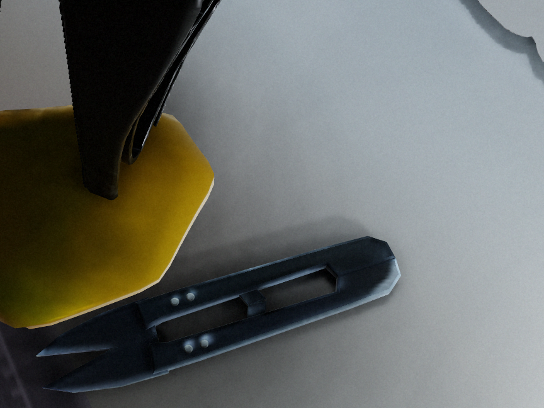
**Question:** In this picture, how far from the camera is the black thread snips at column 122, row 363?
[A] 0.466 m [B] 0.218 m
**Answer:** B

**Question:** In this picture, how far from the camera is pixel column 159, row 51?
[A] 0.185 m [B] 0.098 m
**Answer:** B

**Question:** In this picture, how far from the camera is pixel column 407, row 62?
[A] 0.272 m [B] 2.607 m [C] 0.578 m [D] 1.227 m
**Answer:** A

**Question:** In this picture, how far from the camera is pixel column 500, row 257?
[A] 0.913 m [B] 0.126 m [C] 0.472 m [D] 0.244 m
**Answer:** D

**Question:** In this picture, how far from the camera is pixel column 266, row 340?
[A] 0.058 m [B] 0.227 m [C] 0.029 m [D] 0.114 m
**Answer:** B

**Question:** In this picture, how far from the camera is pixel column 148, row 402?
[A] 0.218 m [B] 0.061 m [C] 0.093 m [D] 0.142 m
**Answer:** A

